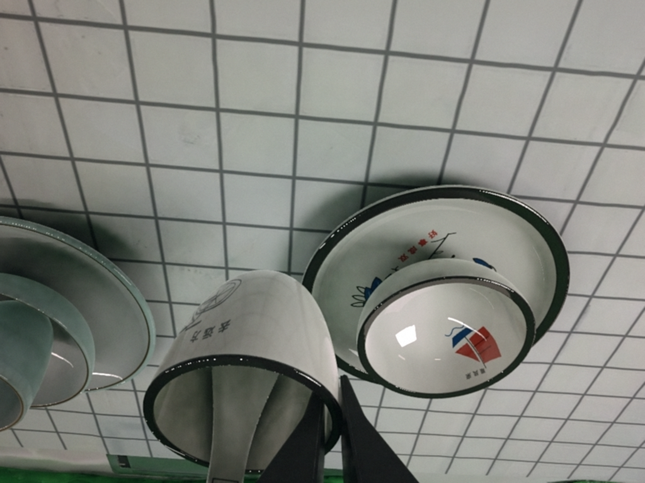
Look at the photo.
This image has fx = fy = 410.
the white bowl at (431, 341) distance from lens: 0.31 metres
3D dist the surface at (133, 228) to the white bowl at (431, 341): 0.24 metres
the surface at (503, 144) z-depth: 0.25 metres
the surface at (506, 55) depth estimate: 0.22 metres
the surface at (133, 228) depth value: 0.29 metres
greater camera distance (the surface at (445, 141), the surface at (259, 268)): the surface at (259, 268)
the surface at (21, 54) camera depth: 0.23 metres
